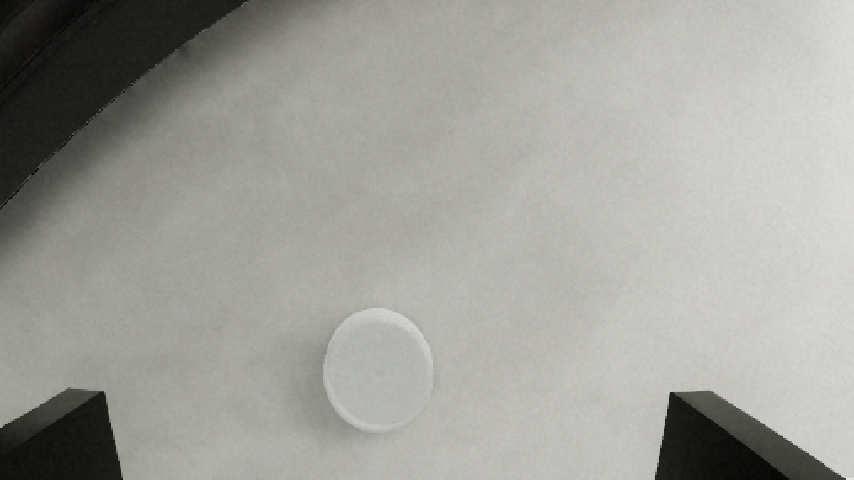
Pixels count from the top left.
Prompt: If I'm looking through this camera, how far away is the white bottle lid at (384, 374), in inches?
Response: 5

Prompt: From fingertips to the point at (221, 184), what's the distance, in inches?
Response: 3

